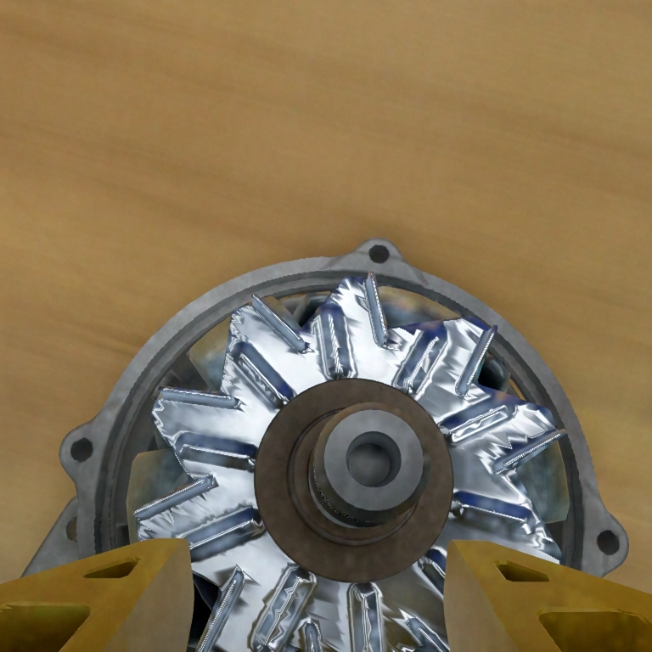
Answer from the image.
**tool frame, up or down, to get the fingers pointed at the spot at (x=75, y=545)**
Shift down.

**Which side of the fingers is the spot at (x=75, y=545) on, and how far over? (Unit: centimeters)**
About 7.1 centimeters left.

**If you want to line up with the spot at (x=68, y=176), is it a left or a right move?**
My answer: left.

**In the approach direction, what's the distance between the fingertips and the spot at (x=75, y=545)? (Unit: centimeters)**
7.2 centimeters more.

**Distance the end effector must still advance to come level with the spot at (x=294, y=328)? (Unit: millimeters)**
Close to 52 millimeters.

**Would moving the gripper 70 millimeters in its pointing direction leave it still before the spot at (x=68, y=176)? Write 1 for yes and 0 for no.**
1

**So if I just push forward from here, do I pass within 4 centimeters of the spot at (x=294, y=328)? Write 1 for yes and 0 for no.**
1

